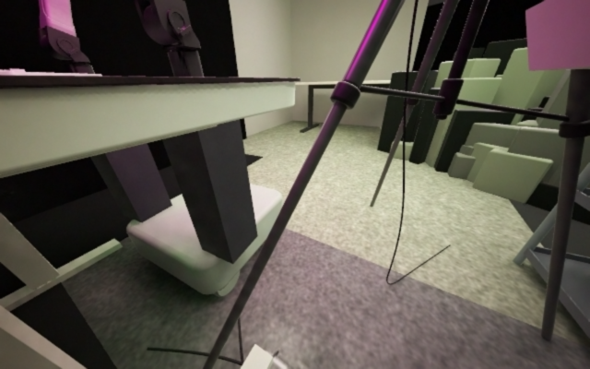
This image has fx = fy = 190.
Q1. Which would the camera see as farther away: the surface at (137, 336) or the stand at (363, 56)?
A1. My answer is the surface at (137, 336).

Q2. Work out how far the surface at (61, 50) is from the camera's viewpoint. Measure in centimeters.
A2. 55.0 centimetres.

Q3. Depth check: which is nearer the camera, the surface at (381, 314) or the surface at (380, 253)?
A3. Closer: the surface at (381, 314)

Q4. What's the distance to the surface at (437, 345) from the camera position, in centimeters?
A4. About 59.2 centimetres from the camera.

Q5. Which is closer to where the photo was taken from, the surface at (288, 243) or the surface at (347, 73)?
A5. The surface at (347, 73), I think.

